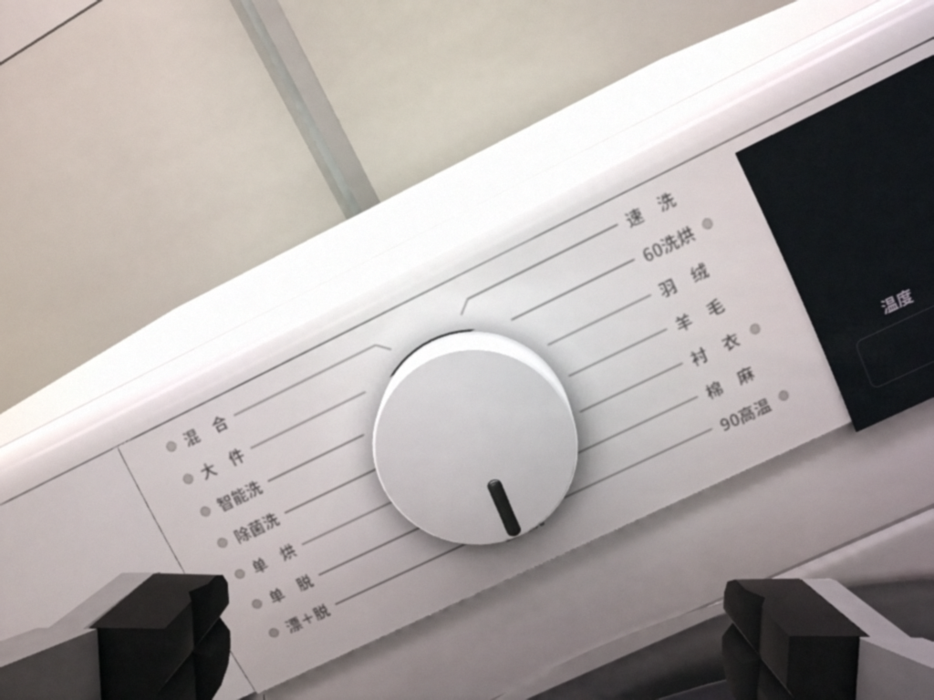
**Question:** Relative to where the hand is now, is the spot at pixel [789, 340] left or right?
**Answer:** Right.

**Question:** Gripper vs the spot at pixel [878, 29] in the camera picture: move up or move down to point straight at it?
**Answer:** Up.

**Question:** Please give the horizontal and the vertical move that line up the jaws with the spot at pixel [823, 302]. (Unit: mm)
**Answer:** Right 95 millimetres / up 49 millimetres.

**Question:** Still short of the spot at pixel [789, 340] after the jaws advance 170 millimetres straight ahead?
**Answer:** No.

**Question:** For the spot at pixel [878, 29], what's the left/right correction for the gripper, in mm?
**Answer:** Right 108 millimetres.

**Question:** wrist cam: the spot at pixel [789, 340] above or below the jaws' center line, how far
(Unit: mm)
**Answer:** Up 39 millimetres.

